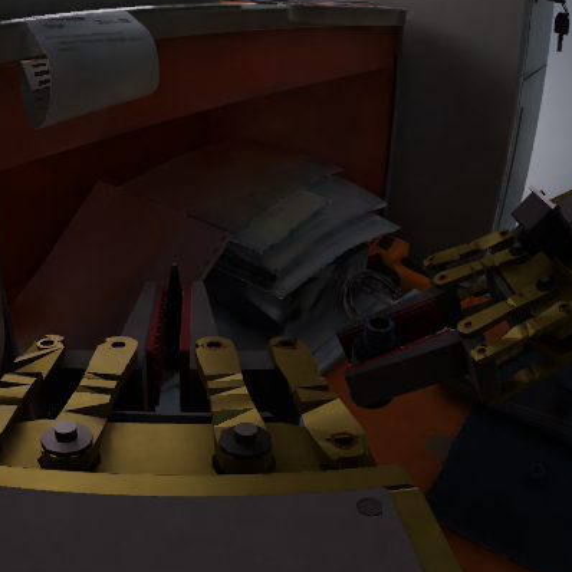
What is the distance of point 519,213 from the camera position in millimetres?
249

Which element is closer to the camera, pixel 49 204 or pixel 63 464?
pixel 63 464

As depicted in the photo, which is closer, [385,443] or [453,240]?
[385,443]

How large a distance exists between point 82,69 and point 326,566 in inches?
8.29

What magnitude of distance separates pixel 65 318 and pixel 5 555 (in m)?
0.451

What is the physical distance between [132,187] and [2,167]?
0.325m

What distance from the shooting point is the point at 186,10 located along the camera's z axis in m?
0.280

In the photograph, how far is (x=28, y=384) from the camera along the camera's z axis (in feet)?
0.376

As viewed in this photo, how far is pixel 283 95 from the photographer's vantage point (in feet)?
2.154

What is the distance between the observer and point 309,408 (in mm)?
119

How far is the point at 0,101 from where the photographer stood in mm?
207

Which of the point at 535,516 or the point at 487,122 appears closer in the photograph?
the point at 535,516

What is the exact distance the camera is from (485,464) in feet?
1.321

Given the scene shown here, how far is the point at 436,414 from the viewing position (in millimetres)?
454

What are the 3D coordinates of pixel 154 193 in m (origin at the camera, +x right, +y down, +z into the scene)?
(-0.132, -0.094, 0.529)

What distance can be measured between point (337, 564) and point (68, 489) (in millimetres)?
44

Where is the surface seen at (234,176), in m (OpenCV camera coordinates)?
(-0.052, -0.114, 0.553)
